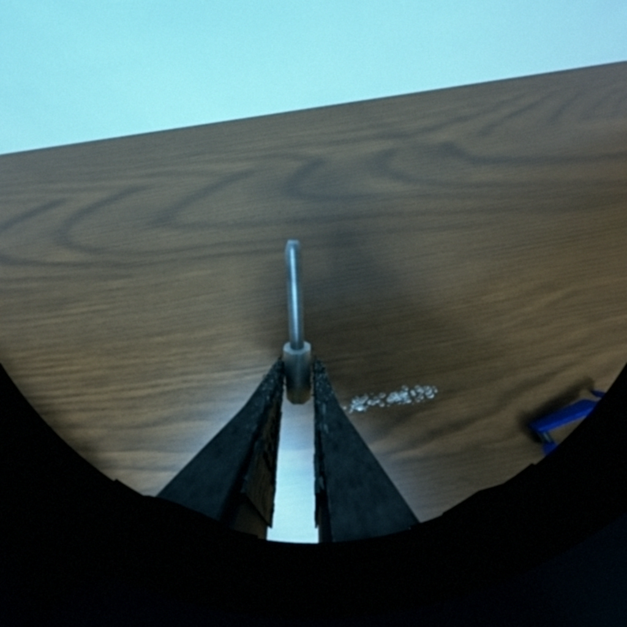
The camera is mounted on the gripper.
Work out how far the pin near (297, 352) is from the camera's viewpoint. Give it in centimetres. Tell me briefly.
It's 9.2 cm away.

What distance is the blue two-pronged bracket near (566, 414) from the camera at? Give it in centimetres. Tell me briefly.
15.2 cm or so.

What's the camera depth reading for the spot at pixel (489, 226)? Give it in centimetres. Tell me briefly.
Maybe 18.8 cm.

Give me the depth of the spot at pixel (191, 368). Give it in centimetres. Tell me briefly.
Maybe 17.7 cm.

